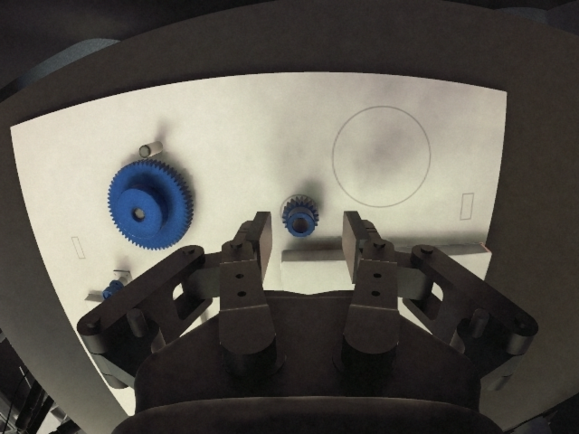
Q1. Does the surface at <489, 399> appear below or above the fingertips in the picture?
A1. Below

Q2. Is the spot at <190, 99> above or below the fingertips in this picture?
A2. Above

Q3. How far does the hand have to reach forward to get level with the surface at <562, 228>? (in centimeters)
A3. Roughly 4.4cm

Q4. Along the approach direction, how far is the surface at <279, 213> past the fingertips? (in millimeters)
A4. Roughly 33mm

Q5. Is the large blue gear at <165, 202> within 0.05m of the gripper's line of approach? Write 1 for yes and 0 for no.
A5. 0

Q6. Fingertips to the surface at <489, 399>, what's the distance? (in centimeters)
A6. Roughly 38.2cm

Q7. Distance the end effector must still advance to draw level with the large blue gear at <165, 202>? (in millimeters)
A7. Roughly 20mm

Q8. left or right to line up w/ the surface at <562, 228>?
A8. Right

